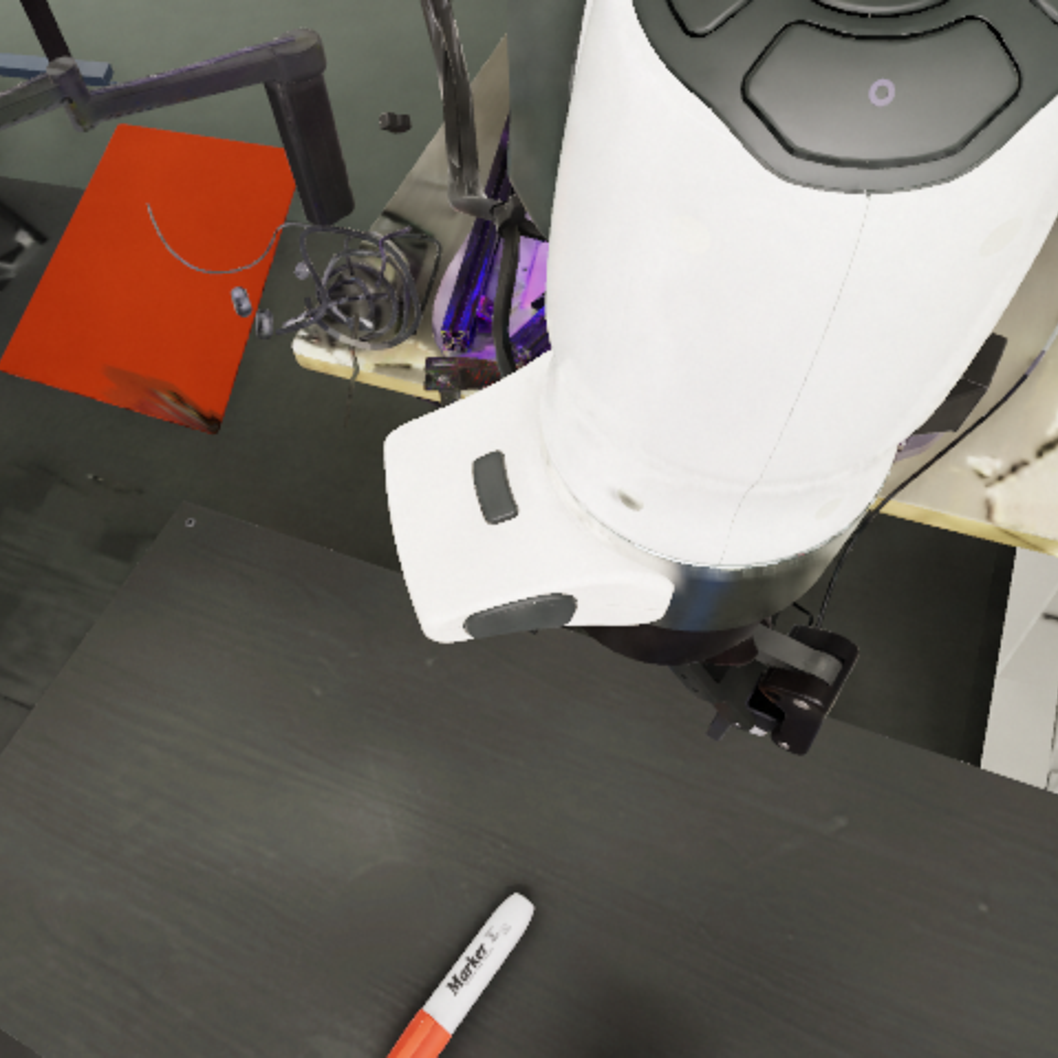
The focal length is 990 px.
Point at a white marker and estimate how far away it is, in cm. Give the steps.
Position in the image: (472, 975)
Endpoints: (438, 1020), (524, 898)
Apparent size = sqrt((524 - 438)**2 + (1020 - 898)**2) = 149 px
True size ~ 8.3 cm
Depth = focal length * true size / apparent size = 990 * 8.3 / 149 = 55.1 cm
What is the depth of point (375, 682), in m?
0.71
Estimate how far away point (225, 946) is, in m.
0.62
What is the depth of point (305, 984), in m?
0.60
